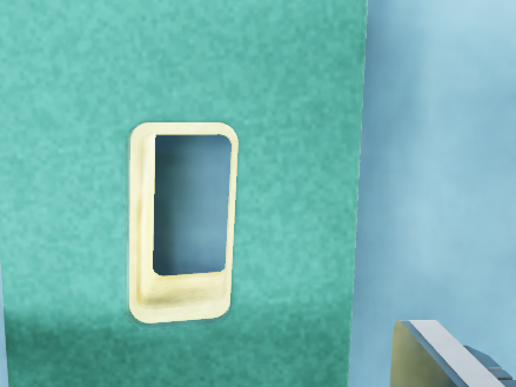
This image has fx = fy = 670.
i need the depth for pixel (230, 252)
(Unit: cm)
Answer:
Approx. 13.8 cm.
In the gripper's own coordinates, how far up or down is pixel (230, 252) from its approach axis (cm)?
Answer:
2.0 cm up.
Lateral shift needed to align the end effector with pixel (230, 252) (cm)?
Answer:
1.2 cm right.
